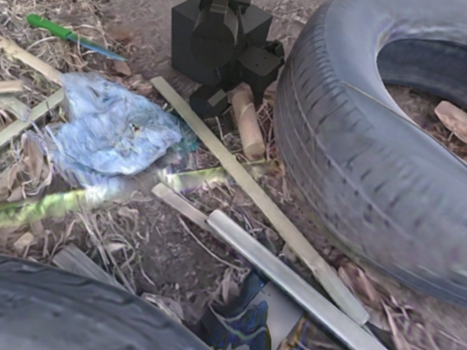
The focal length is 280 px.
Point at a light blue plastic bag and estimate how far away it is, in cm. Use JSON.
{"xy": [111, 134], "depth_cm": 46.9}
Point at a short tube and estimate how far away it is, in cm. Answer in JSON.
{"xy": [257, 144], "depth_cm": 49.5}
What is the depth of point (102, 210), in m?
0.41
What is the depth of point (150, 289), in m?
0.38
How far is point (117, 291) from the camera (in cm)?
19.2
